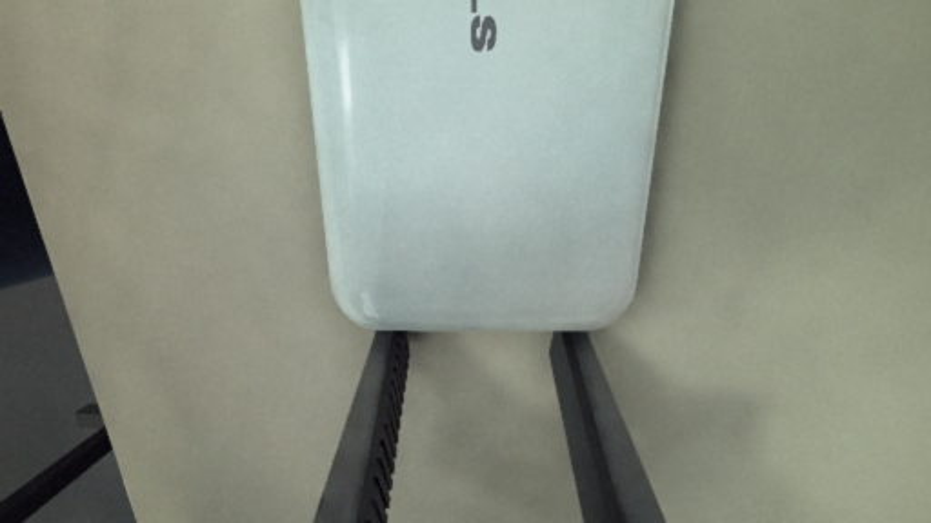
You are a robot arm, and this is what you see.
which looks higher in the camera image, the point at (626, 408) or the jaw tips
The jaw tips are higher in the camera image.

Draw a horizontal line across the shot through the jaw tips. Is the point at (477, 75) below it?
No.

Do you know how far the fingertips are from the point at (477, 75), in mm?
roughly 80 mm

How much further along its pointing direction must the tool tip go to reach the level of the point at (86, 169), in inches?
That'd be 1.1 in.

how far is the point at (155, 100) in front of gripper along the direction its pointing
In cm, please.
It's 3.7 cm.

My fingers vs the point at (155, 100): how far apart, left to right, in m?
Best guess: 0.102 m left.

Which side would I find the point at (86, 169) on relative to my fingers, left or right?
The answer is left.

